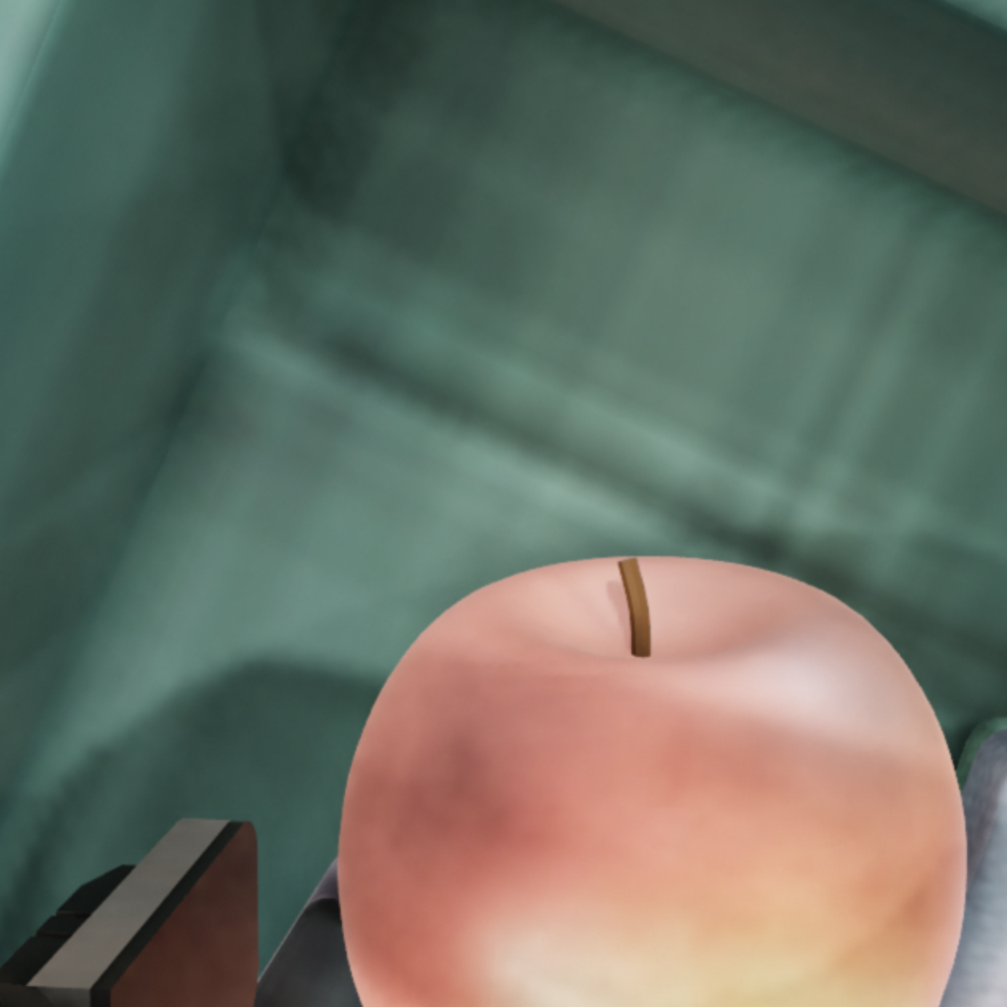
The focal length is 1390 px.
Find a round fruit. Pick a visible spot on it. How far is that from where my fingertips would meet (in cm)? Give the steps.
Where the fingertips would meet: pixel (667, 901), depth: about 14.9 cm
Round fruit: pixel (748, 830), depth: about 13.7 cm
Ahead = object depth - fingertip depth = 13.7 - 14.9 = -1.2 cm
Right of the fingertips: about 0.8 cm
Down from the fingertips: about -1.1 cm
Distance = sqrt(ahead^2 + right^2 + down^2) = sqrt((-1.2)^2 + 0.8^2 + (-1.1)^2) = 1.8 cm
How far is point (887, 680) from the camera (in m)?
0.155
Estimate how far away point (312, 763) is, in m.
0.207
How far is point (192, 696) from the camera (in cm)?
20.7
